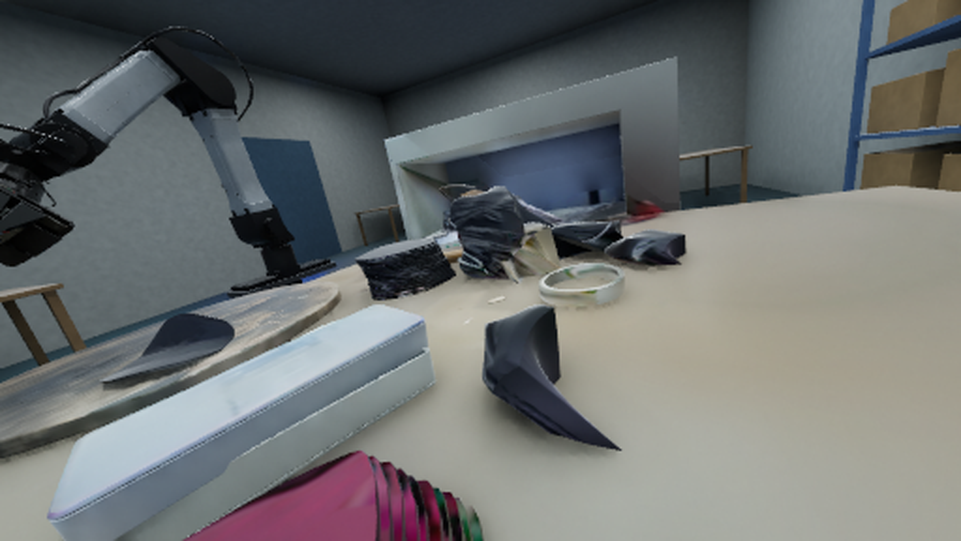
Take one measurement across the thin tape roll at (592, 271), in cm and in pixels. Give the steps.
Actual size ≈ 8.0 cm
Edges: (539, 289), (625, 281)
Size in pixels = √((625 − 539)² + (289 − 281)²) = 86 px
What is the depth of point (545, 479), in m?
0.138
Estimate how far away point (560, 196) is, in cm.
103.0
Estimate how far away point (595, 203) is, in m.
0.998
